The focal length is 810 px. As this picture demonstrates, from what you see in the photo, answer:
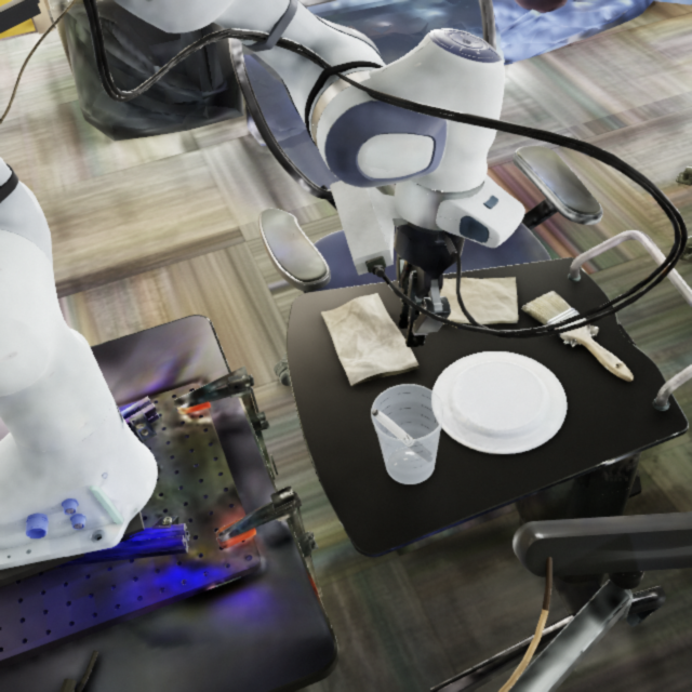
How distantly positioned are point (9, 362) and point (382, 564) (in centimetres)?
125.7

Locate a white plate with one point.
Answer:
(524,397)

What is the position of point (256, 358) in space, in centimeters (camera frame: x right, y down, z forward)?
(-24.5, 3.4, 223.9)

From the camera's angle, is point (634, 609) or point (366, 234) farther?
point (634, 609)

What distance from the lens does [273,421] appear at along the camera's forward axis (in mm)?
2080

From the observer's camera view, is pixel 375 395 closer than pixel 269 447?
Yes

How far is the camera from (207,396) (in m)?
1.084

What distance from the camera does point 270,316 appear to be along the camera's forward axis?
2352 mm

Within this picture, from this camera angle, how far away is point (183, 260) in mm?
2564

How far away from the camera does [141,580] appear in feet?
3.031

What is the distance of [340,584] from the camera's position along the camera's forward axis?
1751 millimetres

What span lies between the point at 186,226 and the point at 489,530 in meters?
1.457

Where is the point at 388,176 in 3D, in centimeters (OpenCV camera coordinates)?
(3.9, -15.3, 73.5)

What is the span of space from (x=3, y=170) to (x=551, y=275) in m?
0.911

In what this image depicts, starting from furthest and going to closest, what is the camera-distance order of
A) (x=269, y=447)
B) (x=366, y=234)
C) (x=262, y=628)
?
(x=269, y=447) > (x=262, y=628) > (x=366, y=234)

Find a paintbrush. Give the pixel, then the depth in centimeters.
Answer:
(617, 366), 118.7 centimeters

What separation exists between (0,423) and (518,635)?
1084 mm

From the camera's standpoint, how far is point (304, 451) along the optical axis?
2005 mm

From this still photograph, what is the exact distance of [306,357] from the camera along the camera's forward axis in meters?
1.265

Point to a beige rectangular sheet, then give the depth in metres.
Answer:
(363, 354), 1.242 metres
